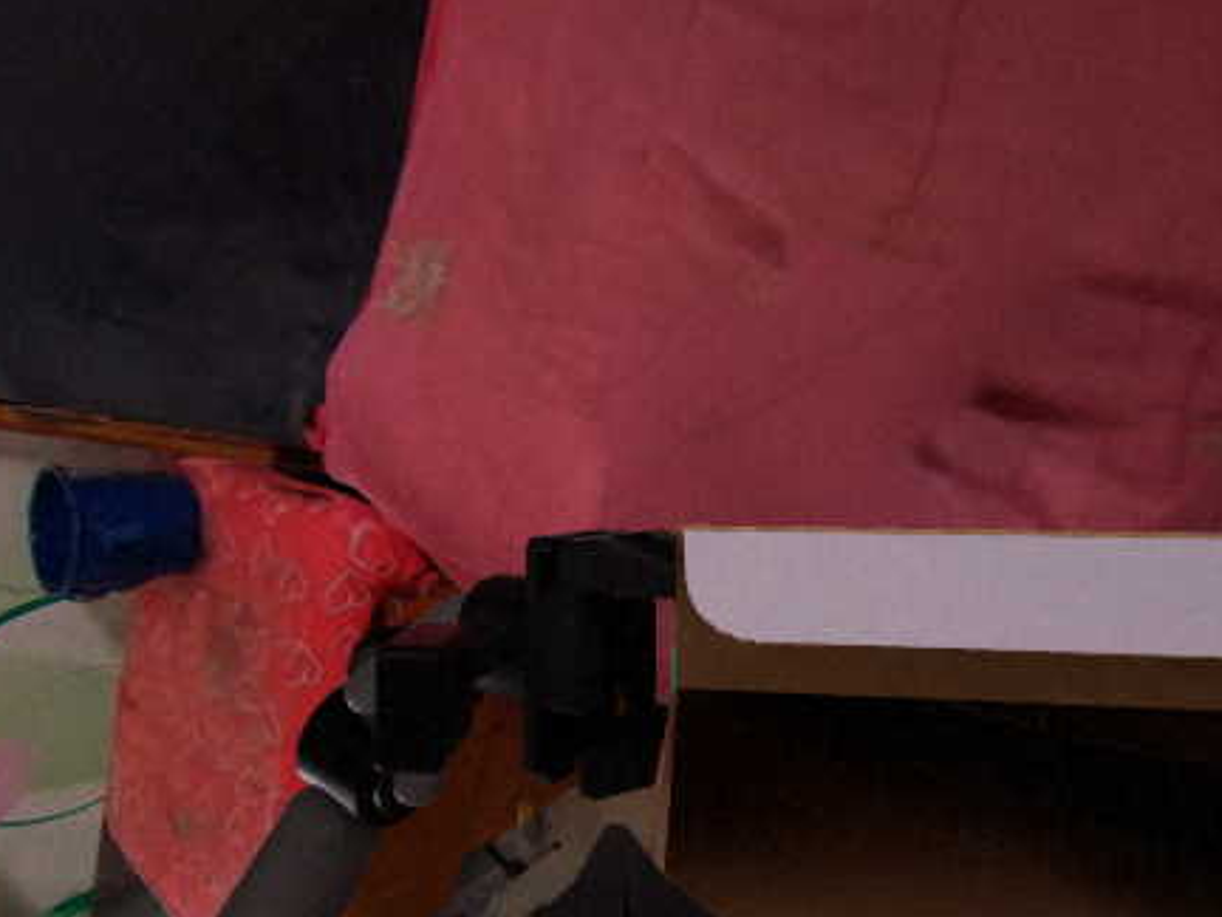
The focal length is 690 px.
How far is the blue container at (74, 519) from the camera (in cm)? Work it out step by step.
True size ~ 9.3 cm
Opposite edges: (110, 596), (118, 470)
Size in the image = sqrt((118 - 110)**2 + (596 - 470)**2) = 126 px
Distance from the camera = focal length * true size / size in the image = 690 * 9.3 / 126 = 50.9 cm
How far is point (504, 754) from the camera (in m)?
0.708
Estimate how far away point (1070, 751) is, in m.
0.201
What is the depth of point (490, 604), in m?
0.312
